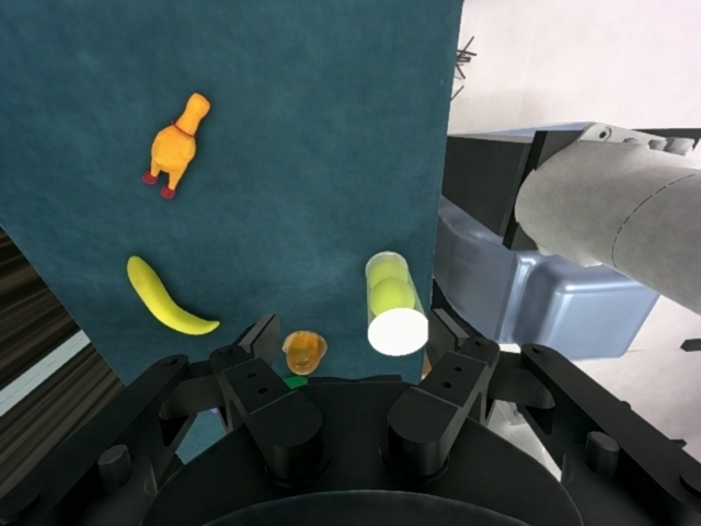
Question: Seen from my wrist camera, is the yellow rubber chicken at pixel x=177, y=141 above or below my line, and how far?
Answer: 0.155 metres up.

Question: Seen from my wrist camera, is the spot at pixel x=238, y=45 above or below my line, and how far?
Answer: 0.262 metres up.

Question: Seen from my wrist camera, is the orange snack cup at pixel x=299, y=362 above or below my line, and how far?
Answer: 0.208 metres down.

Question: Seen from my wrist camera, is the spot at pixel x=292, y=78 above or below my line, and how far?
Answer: 0.232 metres up.

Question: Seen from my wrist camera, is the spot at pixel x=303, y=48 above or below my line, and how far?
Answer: 0.259 metres up.

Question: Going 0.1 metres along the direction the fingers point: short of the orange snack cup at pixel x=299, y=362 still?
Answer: yes

